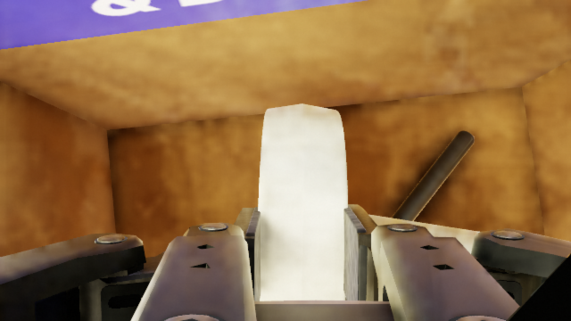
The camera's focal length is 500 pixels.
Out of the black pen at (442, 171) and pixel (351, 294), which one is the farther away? the black pen at (442, 171)
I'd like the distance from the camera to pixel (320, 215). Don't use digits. thirteen centimetres
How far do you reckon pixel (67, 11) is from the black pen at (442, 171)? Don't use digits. twenty centimetres
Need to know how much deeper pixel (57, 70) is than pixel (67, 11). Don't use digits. five centimetres
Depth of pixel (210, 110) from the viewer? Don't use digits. twenty-five centimetres
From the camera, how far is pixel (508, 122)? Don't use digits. twenty-eight centimetres
